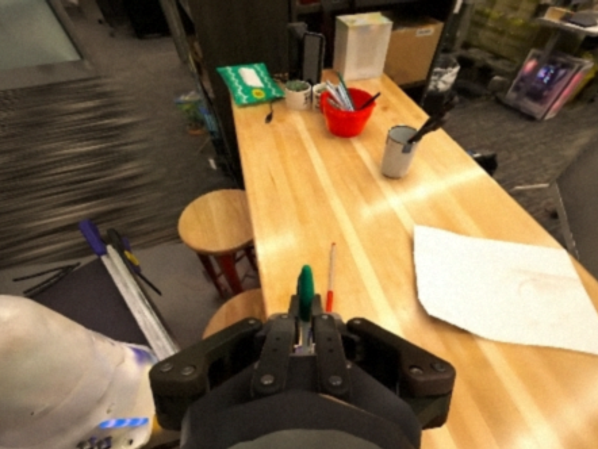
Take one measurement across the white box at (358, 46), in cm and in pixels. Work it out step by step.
Real span ~ 18.4 cm
Opposite edges: (334, 45), (386, 48)
Span in pixels = sqrt((386 - 334)**2 + (48 - 45)**2) = 52 px
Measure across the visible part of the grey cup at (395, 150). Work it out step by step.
Real span ~ 6.9 cm
Opposite edges: (384, 146), (413, 157)
Span in pixels = sqrt((413 - 384)**2 + (157 - 146)**2) = 31 px
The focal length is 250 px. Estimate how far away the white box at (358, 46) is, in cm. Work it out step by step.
Depth = focal length * real span / span in pixels = 250 * 18.4 / 52 = 88.5 cm
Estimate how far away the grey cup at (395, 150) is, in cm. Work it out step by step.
Depth = focal length * real span / span in pixels = 250 * 6.9 / 31 = 55.6 cm
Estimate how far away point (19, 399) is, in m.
0.214
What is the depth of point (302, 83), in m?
0.798
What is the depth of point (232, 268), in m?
0.983
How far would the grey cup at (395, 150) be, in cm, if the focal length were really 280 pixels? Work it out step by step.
Depth = focal length * real span / span in pixels = 280 * 6.9 / 31 = 62.3 cm
